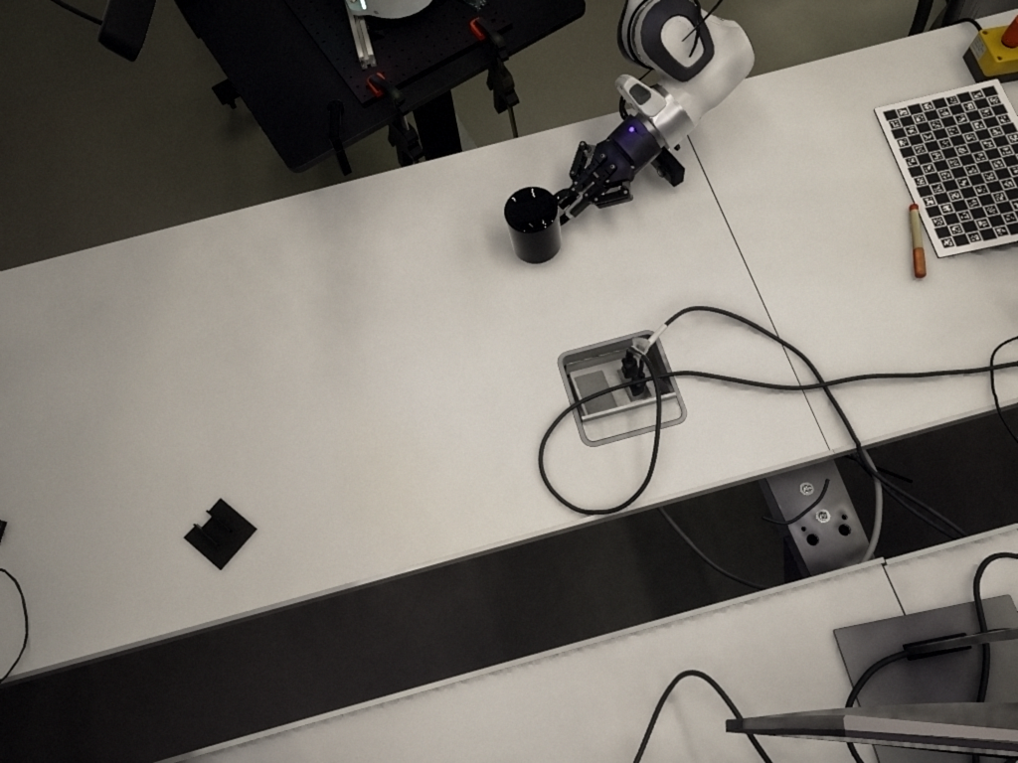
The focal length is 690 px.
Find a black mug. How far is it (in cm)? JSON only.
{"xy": [533, 228], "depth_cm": 103.8}
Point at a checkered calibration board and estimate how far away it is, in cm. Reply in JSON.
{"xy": [960, 200], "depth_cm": 110.2}
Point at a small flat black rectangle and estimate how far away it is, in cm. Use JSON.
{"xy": [222, 539], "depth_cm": 99.3}
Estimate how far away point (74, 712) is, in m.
1.618
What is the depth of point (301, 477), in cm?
102.2
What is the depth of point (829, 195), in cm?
113.6
